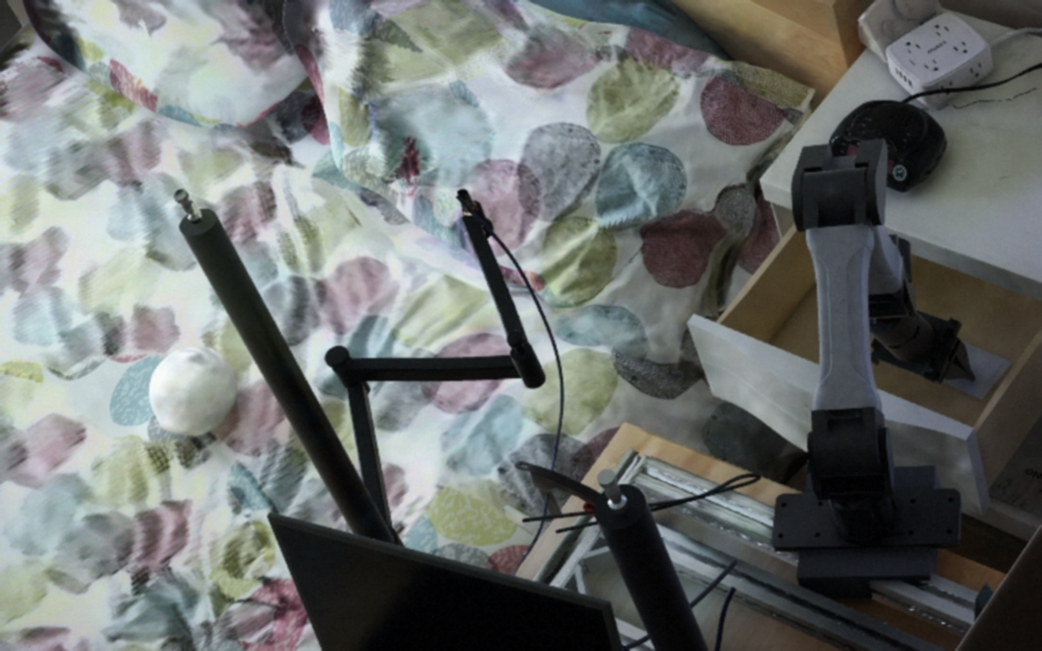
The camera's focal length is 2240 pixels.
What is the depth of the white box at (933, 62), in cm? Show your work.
Real span: about 11.6 cm
Endpoints: (900, 83), (979, 34)
Span in pixels = sqrt((979 - 900)^2 + (83 - 34)^2) = 93 px
Depth = focal length * real span / span in pixels = 2240 * 11.6 / 93 = 279.4 cm
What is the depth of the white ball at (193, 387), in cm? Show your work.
Real span: about 12.2 cm
Endpoints: (193, 347), (193, 435)
Span in pixels = 435 - 347 = 88 px
Depth = focal length * real span / span in pixels = 2240 * 12.2 / 88 = 310.5 cm
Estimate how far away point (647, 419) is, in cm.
304.1
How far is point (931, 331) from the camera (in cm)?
270.2
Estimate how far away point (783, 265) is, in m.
2.88
